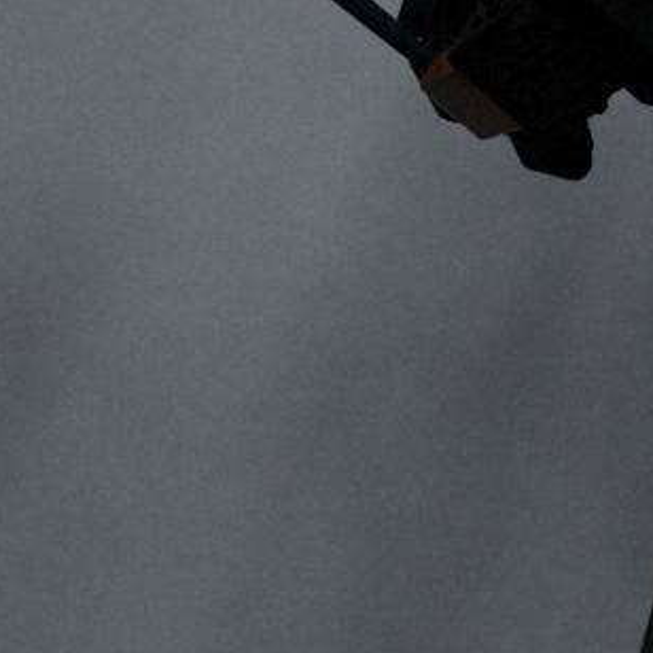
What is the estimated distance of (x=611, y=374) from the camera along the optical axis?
0.467 m

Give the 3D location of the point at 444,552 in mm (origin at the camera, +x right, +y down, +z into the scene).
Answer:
(44, 84, 442)

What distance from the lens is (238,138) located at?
55.0 cm

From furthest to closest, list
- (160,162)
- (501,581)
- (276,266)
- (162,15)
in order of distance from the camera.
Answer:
(162,15)
(160,162)
(276,266)
(501,581)

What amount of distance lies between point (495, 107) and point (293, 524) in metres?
0.210

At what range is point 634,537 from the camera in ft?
1.424

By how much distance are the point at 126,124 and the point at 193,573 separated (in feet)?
0.737

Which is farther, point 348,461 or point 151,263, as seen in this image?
point 151,263

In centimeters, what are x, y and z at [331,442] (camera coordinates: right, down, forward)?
(0.3, 4.5, 46.9)

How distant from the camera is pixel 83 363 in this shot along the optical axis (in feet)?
1.646

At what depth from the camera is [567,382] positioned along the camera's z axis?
18.41 inches

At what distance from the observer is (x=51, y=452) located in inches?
19.04

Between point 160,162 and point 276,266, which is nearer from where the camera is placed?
point 276,266

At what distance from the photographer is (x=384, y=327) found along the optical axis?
0.491 meters

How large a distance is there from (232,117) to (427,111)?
94 millimetres

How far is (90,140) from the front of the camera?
56.0 centimetres

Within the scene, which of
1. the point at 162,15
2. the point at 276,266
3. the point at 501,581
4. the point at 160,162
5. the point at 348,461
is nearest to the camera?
the point at 501,581

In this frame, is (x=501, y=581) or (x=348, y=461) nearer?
(x=501, y=581)

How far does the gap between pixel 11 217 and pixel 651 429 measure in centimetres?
30.0

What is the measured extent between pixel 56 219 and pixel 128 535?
0.517ft

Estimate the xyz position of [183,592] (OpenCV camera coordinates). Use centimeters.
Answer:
(-5.2, 9.8, 44.9)

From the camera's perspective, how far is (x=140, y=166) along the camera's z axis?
0.549m

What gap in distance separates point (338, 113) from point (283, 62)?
0.145ft
